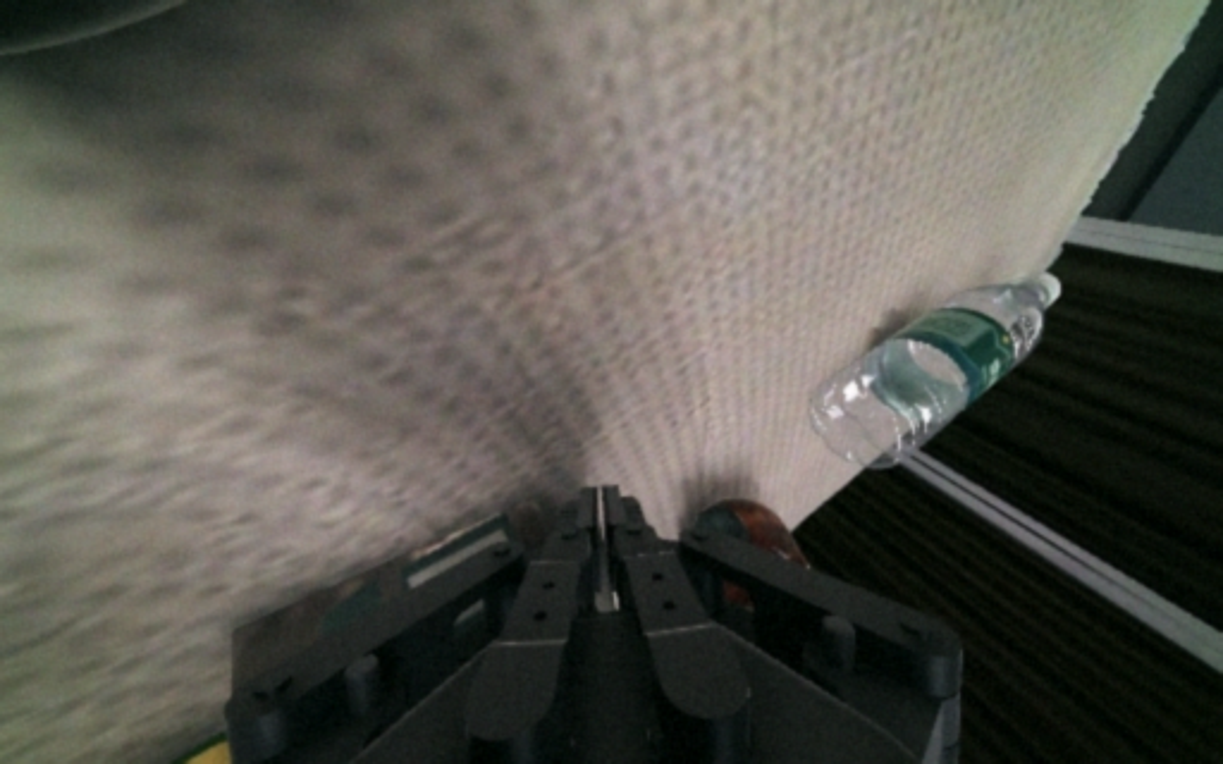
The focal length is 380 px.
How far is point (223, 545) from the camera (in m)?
0.107
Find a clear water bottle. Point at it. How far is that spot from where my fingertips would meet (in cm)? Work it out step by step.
Where the fingertips would meet: at (601, 518), depth ≈ 14.7 cm
Clear water bottle: at (882, 402), depth ≈ 21.1 cm
Ahead = object depth − fingertip depth = 21.1 − 14.7 = 6.4 cm
Right of the fingertips ≈ 15.6 cm
Down from the fingertips ≈ -4.1 cm
Straight-line distance = √(ahead² + right² + down²) = √(6.4² + 15.6² + (-4.1)²) = 17.4 cm
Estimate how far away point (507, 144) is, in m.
0.092
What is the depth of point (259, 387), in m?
0.092
